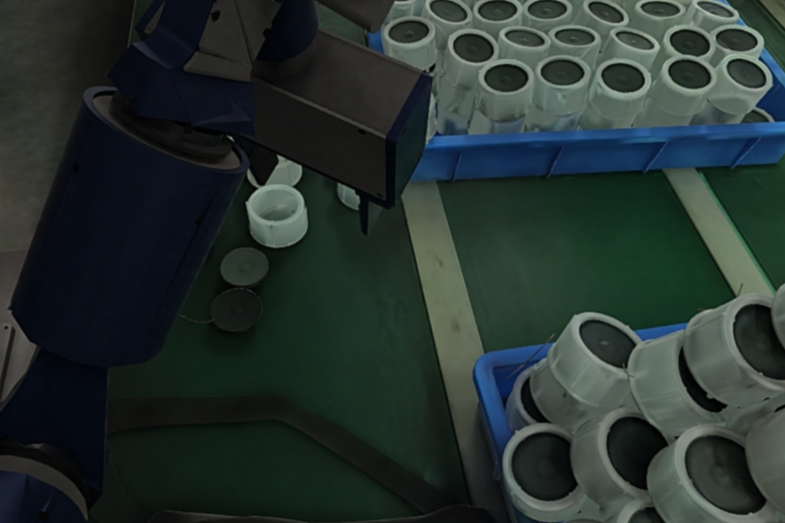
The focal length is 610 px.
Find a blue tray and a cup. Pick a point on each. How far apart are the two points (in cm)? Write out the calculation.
Blue tray: pixel (494, 160), depth ≈ 75.3 cm
Cup: pixel (737, 364), depth ≈ 36.5 cm
Gap across the image ≈ 21.0 cm
Depth gap = 75.3 - 36.5 = 38.8 cm
Total distance = √(gap across the image² + depth gap²) = √(21.0² + 38.8²) = 44.1 cm
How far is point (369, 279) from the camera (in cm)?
68.2
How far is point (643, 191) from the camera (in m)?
0.790
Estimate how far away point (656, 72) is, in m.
0.786
